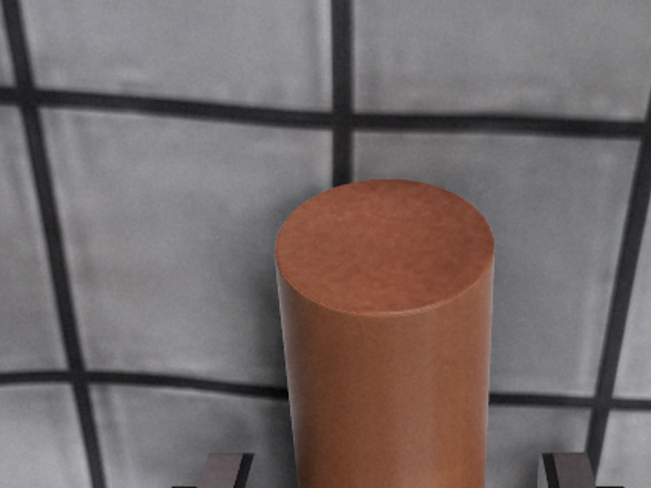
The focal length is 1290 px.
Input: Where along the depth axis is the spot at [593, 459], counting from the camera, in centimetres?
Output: 19.1 centimetres
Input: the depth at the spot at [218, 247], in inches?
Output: 6.7 inches
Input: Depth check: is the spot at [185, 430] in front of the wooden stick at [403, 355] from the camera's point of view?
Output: no
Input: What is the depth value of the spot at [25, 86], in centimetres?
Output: 15.8 centimetres
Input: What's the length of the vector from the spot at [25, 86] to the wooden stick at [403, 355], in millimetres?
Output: 56 millimetres
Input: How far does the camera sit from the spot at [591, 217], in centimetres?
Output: 16.3 centimetres
